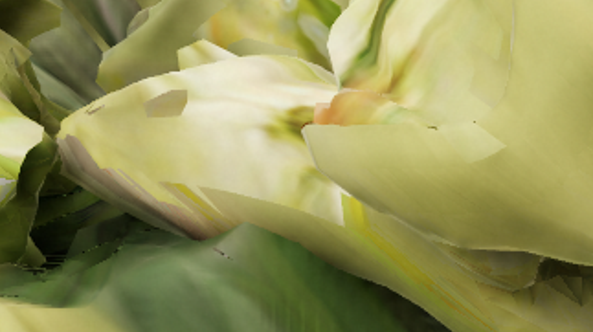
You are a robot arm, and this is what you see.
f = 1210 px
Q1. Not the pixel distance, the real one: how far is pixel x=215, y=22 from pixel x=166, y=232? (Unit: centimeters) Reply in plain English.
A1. Roughly 10.8 centimetres in a straight line.

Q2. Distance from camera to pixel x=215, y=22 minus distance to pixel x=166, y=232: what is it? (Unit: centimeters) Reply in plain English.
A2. About 9.1 centimetres further away.

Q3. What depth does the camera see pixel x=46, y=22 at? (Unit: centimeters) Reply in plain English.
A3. About 32.4 centimetres.

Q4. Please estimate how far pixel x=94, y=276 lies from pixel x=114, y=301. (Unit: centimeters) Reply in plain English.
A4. Roughly 1.2 centimetres.

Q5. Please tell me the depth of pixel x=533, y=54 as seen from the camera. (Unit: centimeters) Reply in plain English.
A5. Estimated at 18.3 centimetres.

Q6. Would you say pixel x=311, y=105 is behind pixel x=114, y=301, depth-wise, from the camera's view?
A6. Yes.

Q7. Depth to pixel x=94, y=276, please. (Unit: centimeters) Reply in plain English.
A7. About 25.9 centimetres from the camera.

